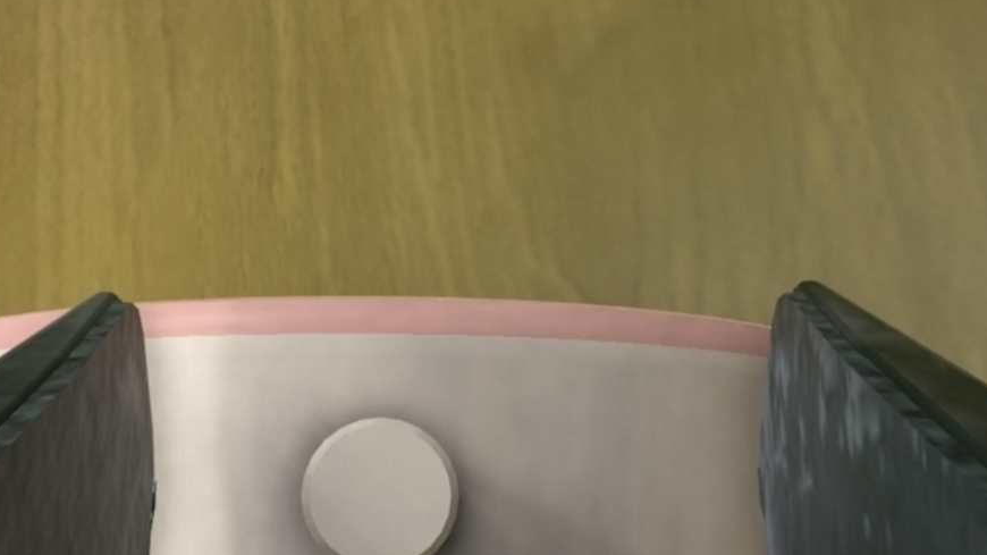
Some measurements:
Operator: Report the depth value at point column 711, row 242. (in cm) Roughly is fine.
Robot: about 18 cm
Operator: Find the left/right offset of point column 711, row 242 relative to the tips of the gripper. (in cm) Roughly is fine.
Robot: right 4 cm
